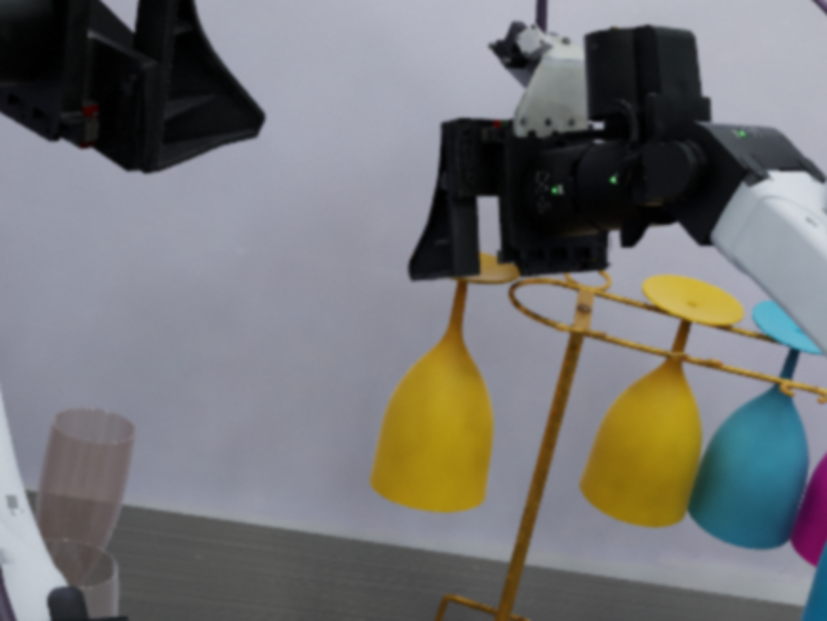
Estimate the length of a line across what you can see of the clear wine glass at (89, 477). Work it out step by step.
True span ≈ 5.4 cm
Endpoints: (41, 468), (126, 485)
Span in pixels = √((126 − 41)² + (485 − 468)²) = 87 px
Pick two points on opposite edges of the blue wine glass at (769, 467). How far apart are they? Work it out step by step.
True span ≈ 7.8 cm
Endpoints: (705, 449), (807, 479)
Span in pixels = √((807 − 705)² + (479 − 449)²) = 106 px
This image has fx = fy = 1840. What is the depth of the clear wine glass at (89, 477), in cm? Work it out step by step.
Depth = focal length × true span / span in pixels = 1840 × 5.4 / 87 = 114.2 cm
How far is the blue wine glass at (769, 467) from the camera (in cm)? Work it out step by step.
Depth = focal length × true span / span in pixels = 1840 × 7.8 / 106 = 135.4 cm
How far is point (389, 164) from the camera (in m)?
1.536
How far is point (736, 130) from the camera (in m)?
1.072
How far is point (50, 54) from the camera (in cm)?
78.6
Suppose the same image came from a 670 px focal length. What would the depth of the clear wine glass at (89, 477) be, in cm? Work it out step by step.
Depth = focal length × true span / span in pixels = 670 × 5.4 / 87 = 41.6 cm
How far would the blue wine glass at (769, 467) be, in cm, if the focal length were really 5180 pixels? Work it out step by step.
Depth = focal length × true span / span in pixels = 5180 × 7.8 / 106 = 381.2 cm
